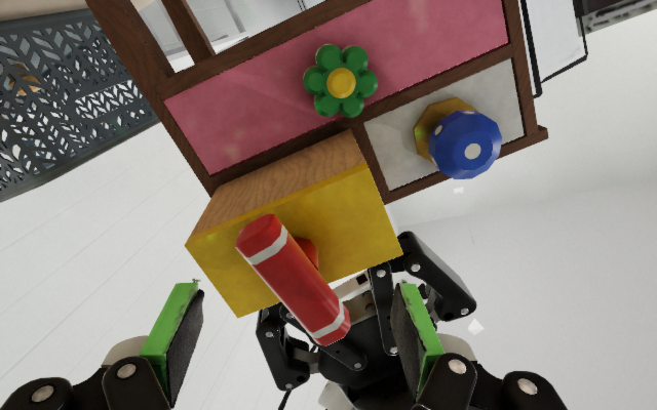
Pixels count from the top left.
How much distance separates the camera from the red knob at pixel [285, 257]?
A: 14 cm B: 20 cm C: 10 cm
A
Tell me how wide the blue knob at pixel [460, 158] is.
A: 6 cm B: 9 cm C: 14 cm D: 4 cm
D
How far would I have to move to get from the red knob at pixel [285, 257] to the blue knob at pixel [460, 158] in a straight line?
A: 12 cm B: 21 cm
A
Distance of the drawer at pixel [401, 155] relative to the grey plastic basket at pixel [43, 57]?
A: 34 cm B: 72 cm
A
